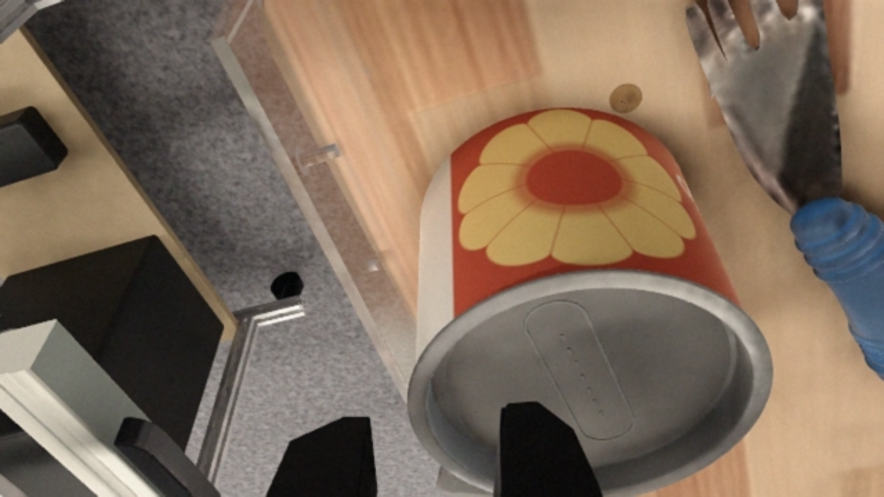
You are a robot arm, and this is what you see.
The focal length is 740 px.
**Question:** Quick check: fingertips to the fork, along the approach axis, how far?
1) 3.4 cm
2) 6.4 cm
**Answer:** 2

**Question:** Advance the TCP 10 cm along its approach direction: would it remain short of the spot at pixel 589,93?
1) Yes
2) No
**Answer:** 2

**Question:** Please check if the fingers are aligned to the fork within 4 cm.
1) No
2) Yes
**Answer:** 1

**Question:** how far left or right do the fingers have to go to be in line with the spot at pixel 589,93
1) 3.3 cm left
2) 3.3 cm right
**Answer:** 2

**Question:** How long is a straight line from the fingertips to the spot at pixel 655,332?
1) 3.1 cm
2) 4.6 cm
**Answer:** 2

**Question:** How far should you strafe to line up with the spot at pixel 601,348?
1) 3.1 cm right
2) 3.1 cm left
**Answer:** 1

**Question:** Ignoring left-right and up-down, how far ahead of the fingers along the gripper's axis is the spot at pixel 601,348?
1) 1.8 cm
2) 2.9 cm
**Answer:** 1

